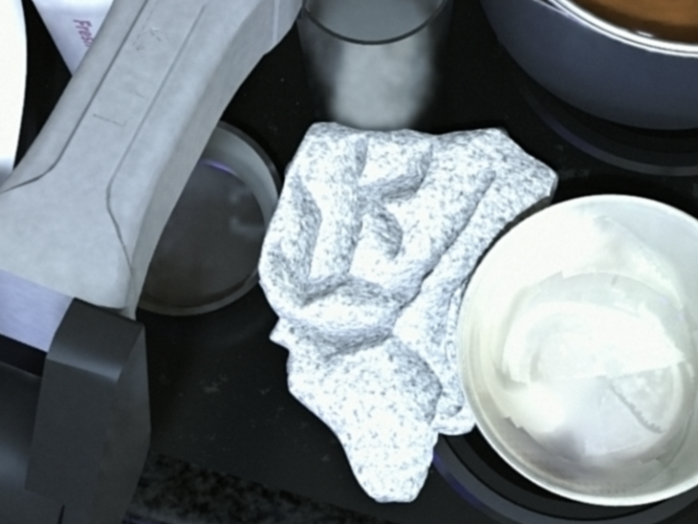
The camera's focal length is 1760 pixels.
Prompt: What is the distance between the cream ceramic bowl located at (x=578, y=312) and the point at (x=523, y=244), measured point to point? Give it in mm. Tell me briefly.
Response: The distance is about 70 millimetres.

Prompt: How much distance separates the camera from the pot located at (x=667, y=95)? Give it in mm. Tell me briefly.
Response: 904 millimetres or so.

Prompt: Give the depth of the cream ceramic bowl located at (x=578, y=312) relative to the camera. Give it in mm. Tell me briefly.
Response: 942 millimetres, roughly.

Prompt: Measure the point at (x=0, y=309) to the pot located at (x=667, y=95), straight line. Give it in mm. Tell me briefly.
Response: Close to 408 millimetres.

